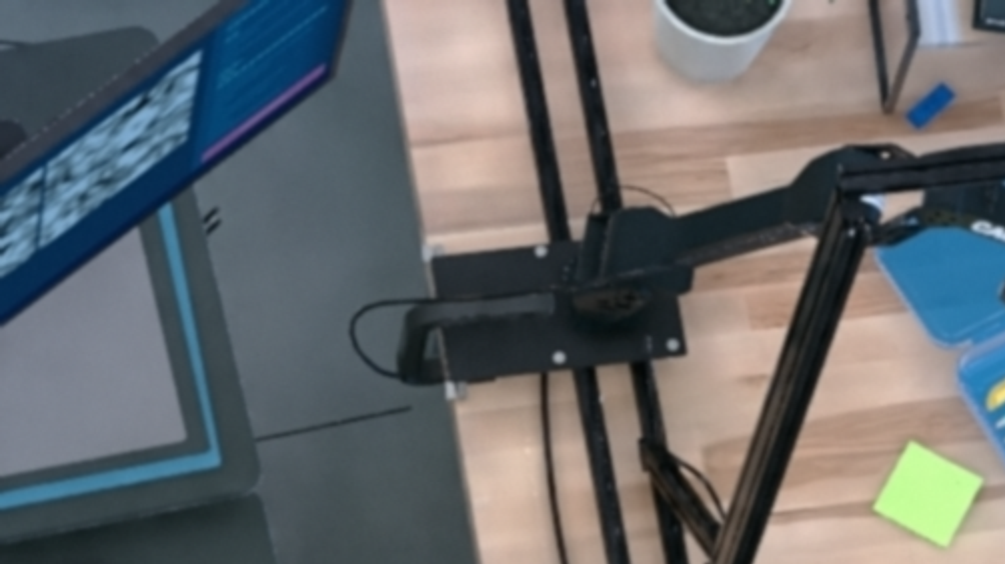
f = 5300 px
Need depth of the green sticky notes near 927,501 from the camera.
about 4.82 m
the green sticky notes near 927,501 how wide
about 0.07 m
